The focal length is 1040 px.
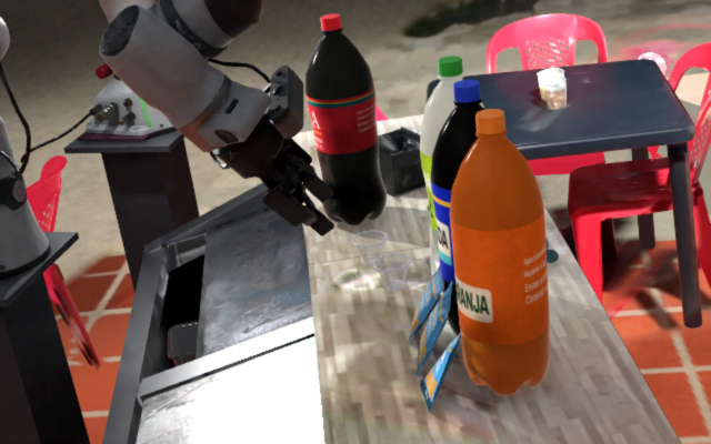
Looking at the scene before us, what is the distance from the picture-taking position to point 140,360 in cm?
171.2

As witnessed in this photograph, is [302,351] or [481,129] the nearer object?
[481,129]

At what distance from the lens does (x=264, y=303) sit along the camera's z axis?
1.737m

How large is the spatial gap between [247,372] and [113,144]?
0.755 m

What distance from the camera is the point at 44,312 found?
5.746 feet

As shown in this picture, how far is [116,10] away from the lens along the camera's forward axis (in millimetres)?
2034

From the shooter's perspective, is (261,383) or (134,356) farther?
(134,356)

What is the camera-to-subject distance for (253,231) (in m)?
1.999

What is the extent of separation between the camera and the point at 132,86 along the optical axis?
1196mm

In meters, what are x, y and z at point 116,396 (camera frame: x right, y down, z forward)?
(-0.376, 0.275, 1.634)

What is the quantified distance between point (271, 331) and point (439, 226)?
0.492 m

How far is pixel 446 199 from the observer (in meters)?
1.215

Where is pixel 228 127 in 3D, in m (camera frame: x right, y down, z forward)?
(-0.145, -0.109, 1.190)

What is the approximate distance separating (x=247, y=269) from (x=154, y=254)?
0.986 feet

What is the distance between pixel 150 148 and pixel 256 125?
35.94 inches

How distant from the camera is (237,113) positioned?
3.920 feet

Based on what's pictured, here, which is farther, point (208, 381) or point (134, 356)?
point (134, 356)
